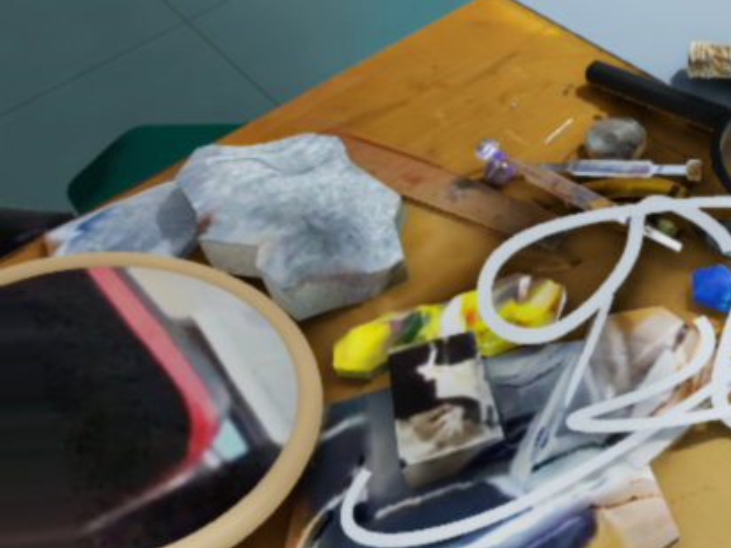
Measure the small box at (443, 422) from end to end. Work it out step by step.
True span ≈ 5.0 cm
Edges: (421, 340), (457, 472)
Span in pixels = √((457 - 421)² + (472 - 340)²) = 137 px
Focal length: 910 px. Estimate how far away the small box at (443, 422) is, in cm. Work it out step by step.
Distance = focal length · true span / span in pixels = 910 · 5.0 / 137 = 33.2 cm
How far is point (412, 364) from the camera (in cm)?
33.0
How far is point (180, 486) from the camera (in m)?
0.299
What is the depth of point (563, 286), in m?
0.357
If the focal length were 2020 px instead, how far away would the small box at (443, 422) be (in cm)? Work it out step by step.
Distance = focal length · true span / span in pixels = 2020 · 5.0 / 137 = 73.7 cm
